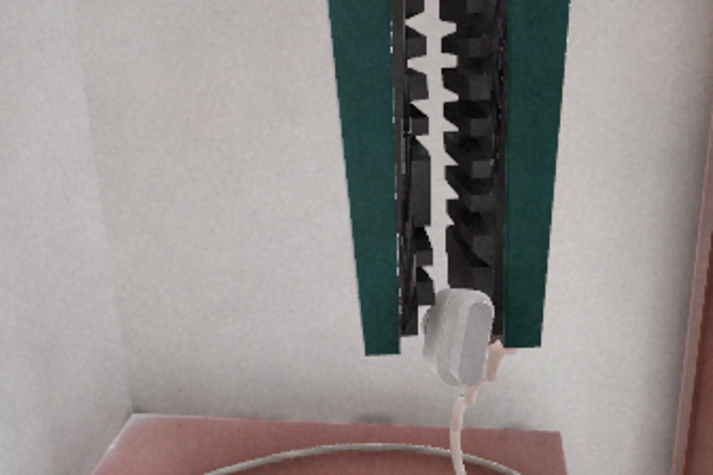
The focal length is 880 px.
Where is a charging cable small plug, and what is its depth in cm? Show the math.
Position in the image: (450, 321)
Edges: (446, 383), (462, 288)
Size in the image = √((462 − 446)² + (383 − 288)²) = 96 px
Actual size ≈ 1.0 cm
Depth = focal length × actual size ÷ size in the image = 880 × 1.0 ÷ 96 = 9.2 cm
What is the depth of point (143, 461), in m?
0.439
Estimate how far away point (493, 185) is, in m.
0.095
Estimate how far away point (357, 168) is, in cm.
9.5
